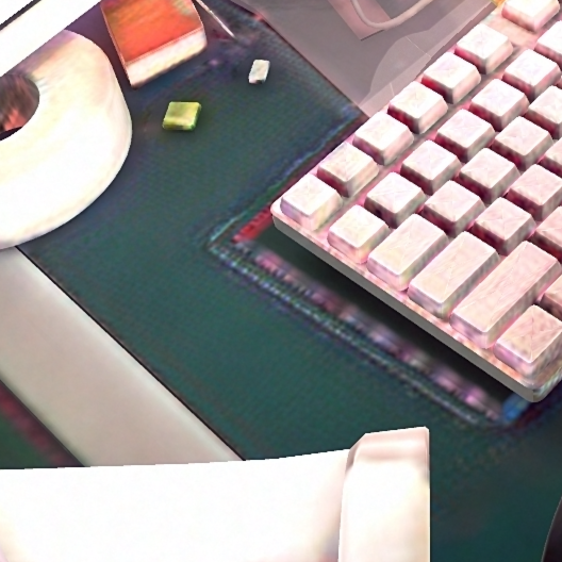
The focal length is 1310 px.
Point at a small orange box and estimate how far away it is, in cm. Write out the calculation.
Position in the image: (156, 13)
Endpoints: (114, 45), (202, 1)
Size in pixels = √((202 − 114)² + (45 − 1)²) = 98 px
Physical size ≈ 4.1 cm
Distance = focal length × physical size ÷ size in pixels = 1310 × 4.1 ÷ 98 = 54.8 cm
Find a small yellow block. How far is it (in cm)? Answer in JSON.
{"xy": [178, 115], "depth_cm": 52.8}
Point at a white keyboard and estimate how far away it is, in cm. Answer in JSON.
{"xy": [549, 168], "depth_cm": 45.9}
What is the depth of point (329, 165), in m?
0.47
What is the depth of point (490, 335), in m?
0.42
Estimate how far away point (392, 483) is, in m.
0.17
